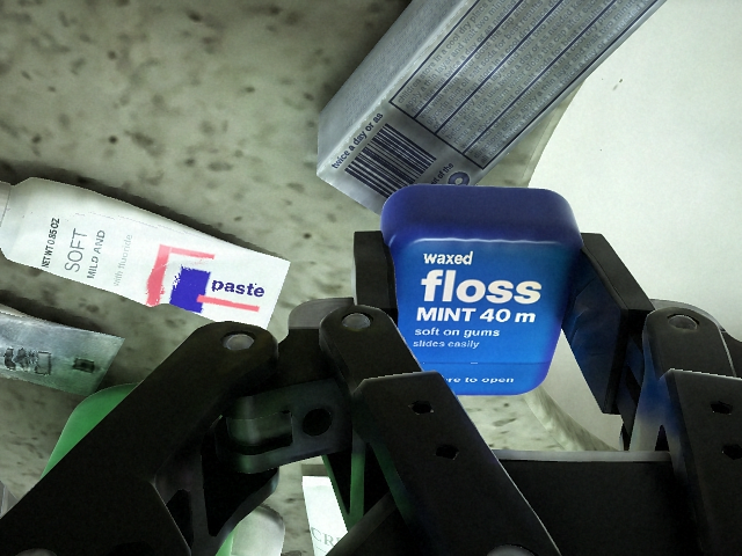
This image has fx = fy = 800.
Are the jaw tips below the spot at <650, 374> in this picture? no
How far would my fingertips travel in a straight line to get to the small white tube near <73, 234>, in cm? 12.1 cm
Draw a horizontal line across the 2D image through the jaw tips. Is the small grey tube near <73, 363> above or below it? below
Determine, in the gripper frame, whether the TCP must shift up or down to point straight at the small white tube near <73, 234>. down
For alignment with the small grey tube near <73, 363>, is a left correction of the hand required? yes
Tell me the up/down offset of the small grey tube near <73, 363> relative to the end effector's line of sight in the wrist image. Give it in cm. 7.7 cm down
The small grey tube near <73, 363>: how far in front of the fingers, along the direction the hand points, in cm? 8.7 cm
